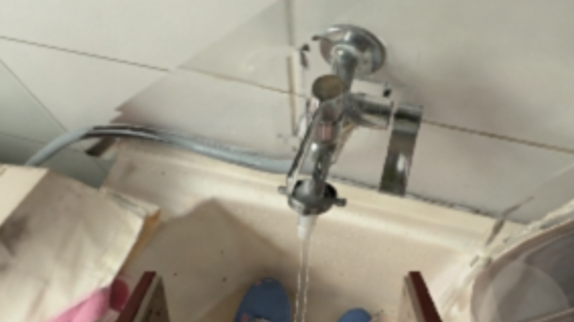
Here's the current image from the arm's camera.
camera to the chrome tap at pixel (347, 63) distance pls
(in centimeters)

I'd say 29.0 centimeters.

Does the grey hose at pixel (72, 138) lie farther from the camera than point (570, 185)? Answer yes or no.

Yes.

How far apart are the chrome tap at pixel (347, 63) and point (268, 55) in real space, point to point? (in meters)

roughly 0.077 meters

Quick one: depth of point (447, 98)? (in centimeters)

About 32.2 centimeters.

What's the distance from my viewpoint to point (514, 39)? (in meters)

Close to 0.257 meters.

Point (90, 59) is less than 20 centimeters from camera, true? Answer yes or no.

No.

